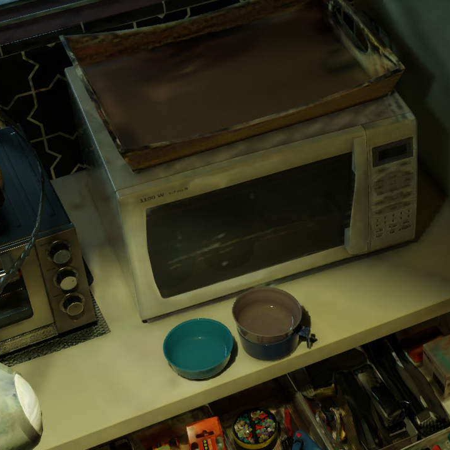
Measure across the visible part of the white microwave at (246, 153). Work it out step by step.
Physical size ~ 56.9 cm
Opposite edges: (94, 199), (407, 105)
Apparent size = sqrt((407 - 94)**2 + (199 - 105)**2) = 327 px
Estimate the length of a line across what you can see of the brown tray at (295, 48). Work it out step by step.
Physical size ~ 50.0 cm
Opposite edges: (93, 105), (369, 24)
Apparent size = sqrt((369 - 93)**2 + (105 - 24)**2) = 288 px
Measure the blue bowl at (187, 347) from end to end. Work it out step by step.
Physical size ~ 11.5 cm
Opposite edges: (163, 348), (232, 348)
Apparent size = 232 - 163 = 69 px
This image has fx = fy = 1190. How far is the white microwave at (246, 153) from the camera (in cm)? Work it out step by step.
Distance from the camera = focal length * physical size / apparent size = 1190 * 56.9 / 327 = 207.1 cm
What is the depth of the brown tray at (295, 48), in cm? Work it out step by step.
Distance from the camera = focal length * physical size / apparent size = 1190 * 50.0 / 288 = 206.6 cm
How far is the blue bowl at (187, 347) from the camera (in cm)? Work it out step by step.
Distance from the camera = focal length * physical size / apparent size = 1190 * 11.5 / 69 = 198.3 cm
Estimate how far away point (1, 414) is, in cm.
124.6
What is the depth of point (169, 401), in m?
1.958
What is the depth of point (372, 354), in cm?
226.4
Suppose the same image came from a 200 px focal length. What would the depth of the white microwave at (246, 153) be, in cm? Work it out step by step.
Distance from the camera = focal length * physical size / apparent size = 200 * 56.9 / 327 = 34.8 cm
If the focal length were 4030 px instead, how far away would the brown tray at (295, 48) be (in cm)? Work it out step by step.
Distance from the camera = focal length * physical size / apparent size = 4030 * 50.0 / 288 = 699.7 cm
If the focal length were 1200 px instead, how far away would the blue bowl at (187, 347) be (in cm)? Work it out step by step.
Distance from the camera = focal length * physical size / apparent size = 1200 * 11.5 / 69 = 200.0 cm
